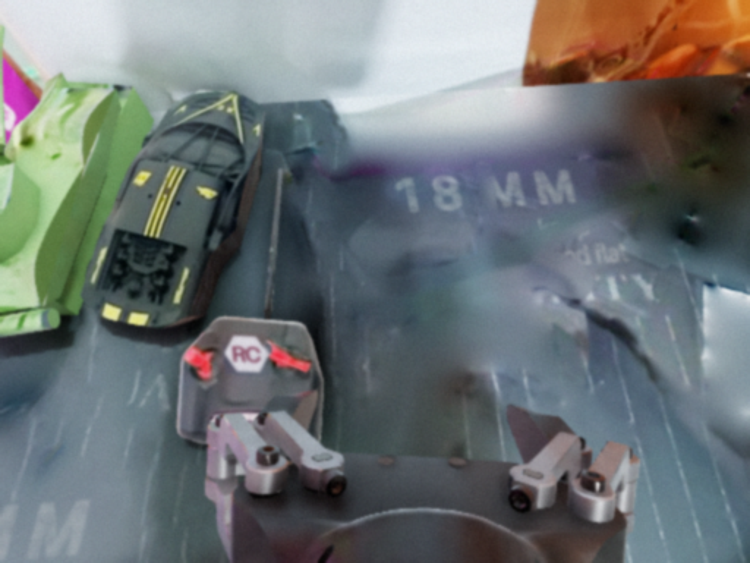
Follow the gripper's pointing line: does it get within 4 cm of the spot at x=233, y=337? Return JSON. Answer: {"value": false}
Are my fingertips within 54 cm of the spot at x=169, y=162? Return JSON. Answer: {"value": true}
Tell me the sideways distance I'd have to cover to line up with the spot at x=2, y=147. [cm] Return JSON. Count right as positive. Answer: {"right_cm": -25.6}
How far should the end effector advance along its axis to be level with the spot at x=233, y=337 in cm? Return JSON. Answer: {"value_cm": 5.6}
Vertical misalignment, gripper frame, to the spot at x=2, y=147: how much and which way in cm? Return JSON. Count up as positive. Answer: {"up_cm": 13.5}
